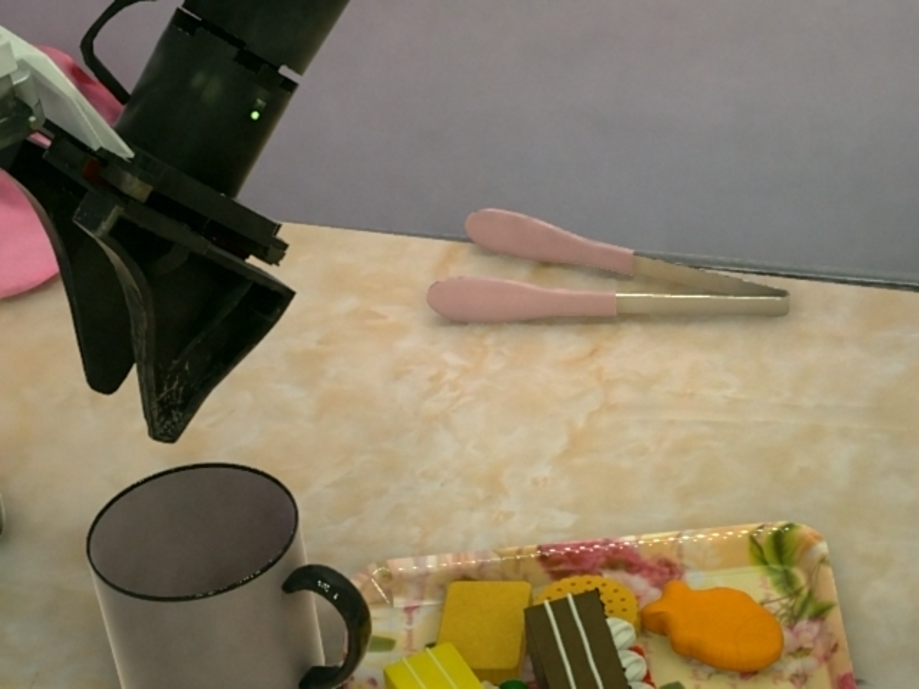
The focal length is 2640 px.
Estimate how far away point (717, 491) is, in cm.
121.5
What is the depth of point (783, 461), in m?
1.23
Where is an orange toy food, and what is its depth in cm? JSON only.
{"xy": [745, 627], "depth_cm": 111.1}
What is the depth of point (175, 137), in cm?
103.5
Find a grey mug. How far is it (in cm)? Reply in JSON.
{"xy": [213, 599], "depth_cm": 106.1}
